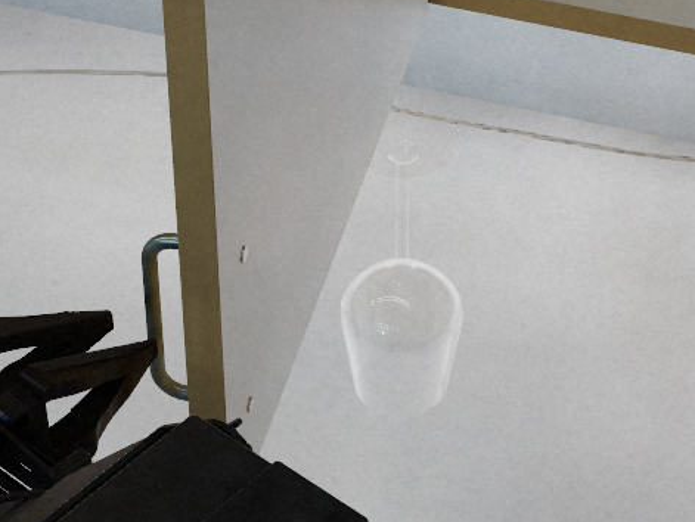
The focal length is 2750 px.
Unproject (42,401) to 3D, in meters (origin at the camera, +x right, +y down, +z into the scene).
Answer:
(-0.142, 0.065, 1.276)

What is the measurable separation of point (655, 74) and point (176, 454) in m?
1.150

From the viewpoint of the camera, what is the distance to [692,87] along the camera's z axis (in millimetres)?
2095

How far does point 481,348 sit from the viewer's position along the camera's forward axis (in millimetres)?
1956

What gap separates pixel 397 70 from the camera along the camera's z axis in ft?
5.366

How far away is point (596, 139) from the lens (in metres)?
2.133

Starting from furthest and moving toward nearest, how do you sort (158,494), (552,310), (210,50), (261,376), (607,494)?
1. (552,310)
2. (607,494)
3. (261,376)
4. (210,50)
5. (158,494)

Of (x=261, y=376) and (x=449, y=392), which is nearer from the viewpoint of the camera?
(x=261, y=376)

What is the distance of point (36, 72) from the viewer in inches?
86.44

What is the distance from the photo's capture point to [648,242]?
6.698ft

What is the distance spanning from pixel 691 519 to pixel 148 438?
2.782ft

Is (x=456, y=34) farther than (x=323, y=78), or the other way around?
(x=456, y=34)

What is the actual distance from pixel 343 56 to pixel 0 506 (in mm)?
459

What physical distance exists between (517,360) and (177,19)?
81.3cm

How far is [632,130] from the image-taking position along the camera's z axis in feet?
7.023

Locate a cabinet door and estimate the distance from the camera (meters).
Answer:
[253,3], 1.253 meters

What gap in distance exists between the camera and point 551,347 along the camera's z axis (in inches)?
77.05

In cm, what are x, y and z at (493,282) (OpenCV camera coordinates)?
(10.7, 1.6, 200.9)
